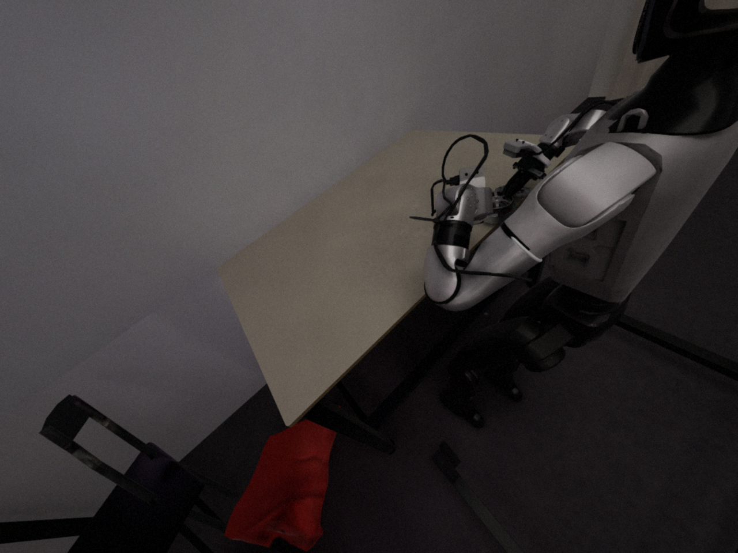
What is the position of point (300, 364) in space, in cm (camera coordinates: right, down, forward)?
(-16.4, 21.2, 57.8)

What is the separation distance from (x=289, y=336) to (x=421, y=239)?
46.6cm

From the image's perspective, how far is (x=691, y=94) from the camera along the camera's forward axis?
23.6 cm

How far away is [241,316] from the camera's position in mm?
764

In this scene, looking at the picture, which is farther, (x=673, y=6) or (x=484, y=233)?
(x=484, y=233)

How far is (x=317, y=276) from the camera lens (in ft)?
2.523

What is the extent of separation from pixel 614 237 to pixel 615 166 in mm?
119

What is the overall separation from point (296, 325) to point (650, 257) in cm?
69.0

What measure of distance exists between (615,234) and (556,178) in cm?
14.0

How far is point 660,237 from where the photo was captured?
295 mm

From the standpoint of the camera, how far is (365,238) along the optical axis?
0.819 metres

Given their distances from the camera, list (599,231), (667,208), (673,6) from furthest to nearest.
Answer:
(599,231)
(667,208)
(673,6)

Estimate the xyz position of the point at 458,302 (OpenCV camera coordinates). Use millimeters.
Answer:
(132, 38, 356)

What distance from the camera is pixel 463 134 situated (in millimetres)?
1082

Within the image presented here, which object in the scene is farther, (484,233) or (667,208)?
(484,233)

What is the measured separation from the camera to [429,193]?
868 millimetres

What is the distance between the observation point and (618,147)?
256mm

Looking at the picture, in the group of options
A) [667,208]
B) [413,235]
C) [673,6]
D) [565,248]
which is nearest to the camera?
[673,6]

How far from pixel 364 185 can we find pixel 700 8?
2.994ft

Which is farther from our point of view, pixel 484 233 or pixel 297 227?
pixel 297 227

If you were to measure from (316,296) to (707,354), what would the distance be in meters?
1.361

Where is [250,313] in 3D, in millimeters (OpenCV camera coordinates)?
(-373, 117, 759)

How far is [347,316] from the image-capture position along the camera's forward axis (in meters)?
0.627
